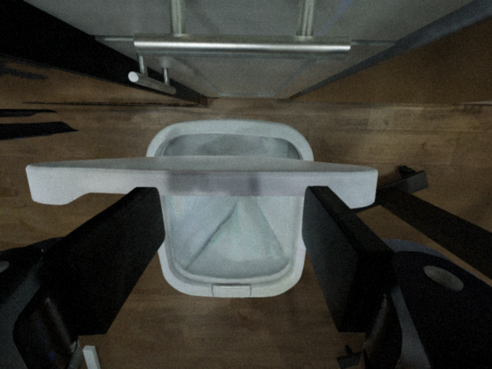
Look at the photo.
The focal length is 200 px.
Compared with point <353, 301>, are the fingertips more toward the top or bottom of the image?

The fingertips are nearer the top of the image than point <353, 301>.

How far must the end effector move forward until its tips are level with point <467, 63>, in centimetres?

Roughly 20.9 cm.

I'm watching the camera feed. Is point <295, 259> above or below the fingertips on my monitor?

In the camera image, point <295, 259> is below the fingertips.

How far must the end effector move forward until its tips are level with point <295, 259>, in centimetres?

Roughly 28.0 cm.

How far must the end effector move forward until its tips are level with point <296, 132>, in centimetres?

Roughly 29.4 cm.

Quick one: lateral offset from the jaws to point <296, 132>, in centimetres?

Best guess: 9.3 cm right.

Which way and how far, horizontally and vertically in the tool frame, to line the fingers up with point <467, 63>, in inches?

Move 10.6 in right and 3.5 in up.

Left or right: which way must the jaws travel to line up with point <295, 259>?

Right, judging by the image.

